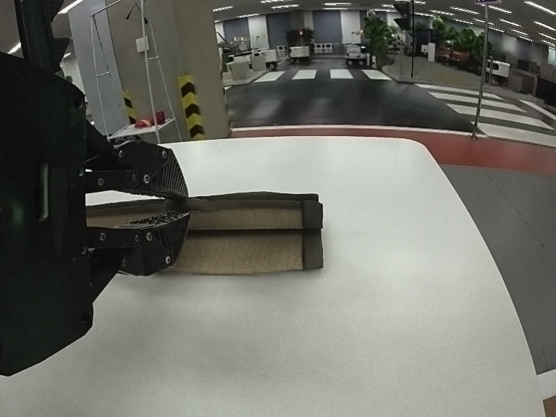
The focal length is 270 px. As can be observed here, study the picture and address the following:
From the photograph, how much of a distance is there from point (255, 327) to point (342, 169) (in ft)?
0.816

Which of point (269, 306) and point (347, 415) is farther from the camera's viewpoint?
point (269, 306)

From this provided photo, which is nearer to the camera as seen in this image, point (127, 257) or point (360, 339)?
point (127, 257)

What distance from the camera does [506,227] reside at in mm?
1266

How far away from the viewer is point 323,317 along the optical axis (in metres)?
0.185

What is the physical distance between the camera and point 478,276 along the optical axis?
0.189 metres

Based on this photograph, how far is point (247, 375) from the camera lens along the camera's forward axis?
153mm

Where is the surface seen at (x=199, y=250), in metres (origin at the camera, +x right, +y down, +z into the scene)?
(-0.074, 0.039, 0.246)

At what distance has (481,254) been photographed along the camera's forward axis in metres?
0.208

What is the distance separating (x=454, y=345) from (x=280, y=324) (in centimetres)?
12.8

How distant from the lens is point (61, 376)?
0.139m

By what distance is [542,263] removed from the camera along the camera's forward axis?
3.229 feet

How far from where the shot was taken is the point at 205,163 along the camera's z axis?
419 millimetres

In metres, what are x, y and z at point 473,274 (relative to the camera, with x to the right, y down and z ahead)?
(0.171, 0.058, 0.192)

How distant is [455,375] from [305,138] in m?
0.412

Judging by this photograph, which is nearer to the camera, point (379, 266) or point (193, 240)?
point (379, 266)

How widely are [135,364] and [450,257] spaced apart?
0.277m
